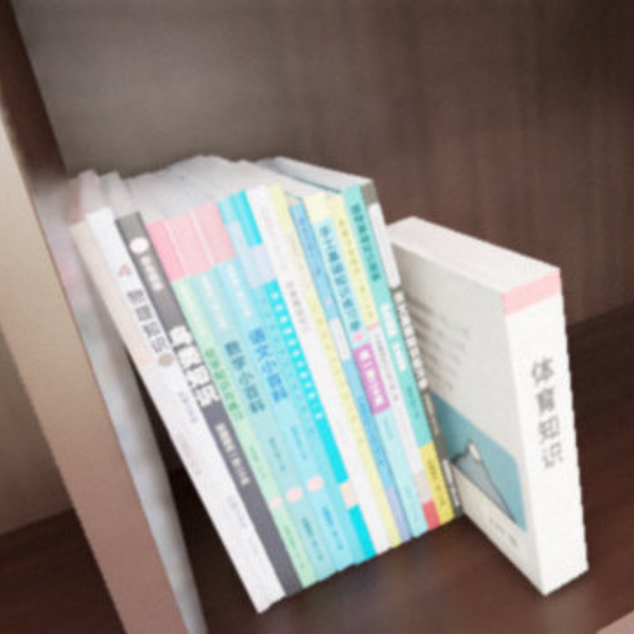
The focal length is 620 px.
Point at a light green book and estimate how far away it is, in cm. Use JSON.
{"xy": [191, 300], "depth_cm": 29.1}
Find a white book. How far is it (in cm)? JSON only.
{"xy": [101, 231], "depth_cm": 26.5}
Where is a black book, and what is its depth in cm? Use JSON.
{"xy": [215, 423], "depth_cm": 31.4}
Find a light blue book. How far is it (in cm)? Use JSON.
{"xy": [337, 541], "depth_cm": 37.3}
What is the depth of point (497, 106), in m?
0.53
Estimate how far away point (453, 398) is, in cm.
35.6
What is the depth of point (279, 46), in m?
0.44
